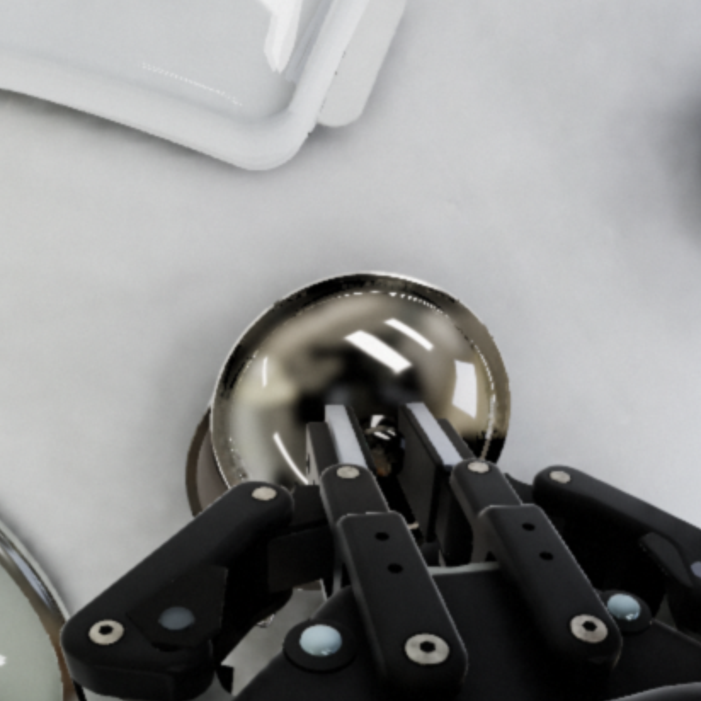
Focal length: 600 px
Let me know the depth of the spot at (184, 547). Reply in plain English. Roughly 9.9 centimetres from the viewpoint.
Find the depth of the spot at (193, 654). Reply in plain English. The camera is 7.4 centimetres from the spot at (193, 654).
Give the depth of the spot at (383, 691) relative to the camera. Reply in plain English. Depth: 7.2 centimetres.
Can you tell how far the spot at (346, 393) is from the camera? Reply in plain English. I'd estimate 17.1 centimetres.
